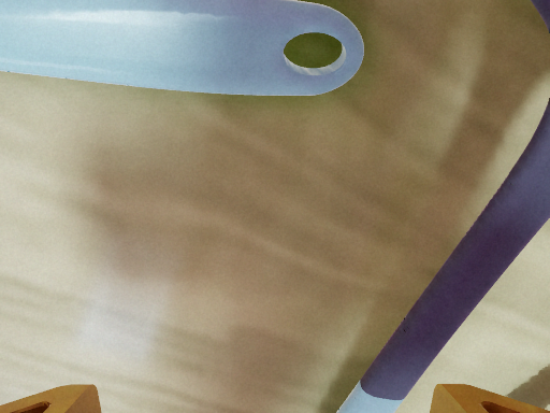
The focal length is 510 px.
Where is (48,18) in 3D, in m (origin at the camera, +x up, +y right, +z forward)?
(0.041, -0.049, 0.111)

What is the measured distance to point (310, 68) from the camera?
0.428 ft

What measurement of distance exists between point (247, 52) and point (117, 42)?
0.029 meters

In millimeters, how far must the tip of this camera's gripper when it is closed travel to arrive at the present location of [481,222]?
63

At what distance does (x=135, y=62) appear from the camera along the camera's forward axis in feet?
0.385

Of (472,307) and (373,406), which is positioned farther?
(373,406)

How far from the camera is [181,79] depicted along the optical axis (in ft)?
0.395

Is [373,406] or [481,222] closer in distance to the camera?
[481,222]

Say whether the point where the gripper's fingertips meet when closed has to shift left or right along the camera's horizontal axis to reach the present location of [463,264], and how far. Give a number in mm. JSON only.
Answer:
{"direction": "right", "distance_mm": 47}

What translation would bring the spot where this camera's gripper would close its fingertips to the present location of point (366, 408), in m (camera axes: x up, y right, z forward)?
(-0.028, 0.031, 0.069)

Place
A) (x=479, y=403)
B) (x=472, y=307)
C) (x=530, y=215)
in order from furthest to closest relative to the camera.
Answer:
(x=472, y=307), (x=530, y=215), (x=479, y=403)

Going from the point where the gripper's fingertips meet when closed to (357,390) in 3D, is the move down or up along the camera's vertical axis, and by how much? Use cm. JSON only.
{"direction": "down", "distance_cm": 2.3}

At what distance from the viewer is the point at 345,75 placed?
125mm

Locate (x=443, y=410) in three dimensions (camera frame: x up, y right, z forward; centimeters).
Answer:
(-3.5, 2.9, 8.8)

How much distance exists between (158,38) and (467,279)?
0.092 m

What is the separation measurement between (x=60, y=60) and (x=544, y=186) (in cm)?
10.8

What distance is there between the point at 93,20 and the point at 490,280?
0.360 feet

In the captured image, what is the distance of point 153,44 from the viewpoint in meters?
0.116

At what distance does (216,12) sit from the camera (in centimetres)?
11.4

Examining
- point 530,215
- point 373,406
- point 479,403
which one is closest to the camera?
point 479,403

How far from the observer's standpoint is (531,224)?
112 mm

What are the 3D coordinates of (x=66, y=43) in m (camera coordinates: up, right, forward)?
(0.036, -0.046, 0.114)

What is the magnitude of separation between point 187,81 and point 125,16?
0.019 metres

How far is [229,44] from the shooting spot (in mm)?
118

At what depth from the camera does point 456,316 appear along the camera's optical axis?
0.134 meters

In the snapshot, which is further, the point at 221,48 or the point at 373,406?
the point at 373,406
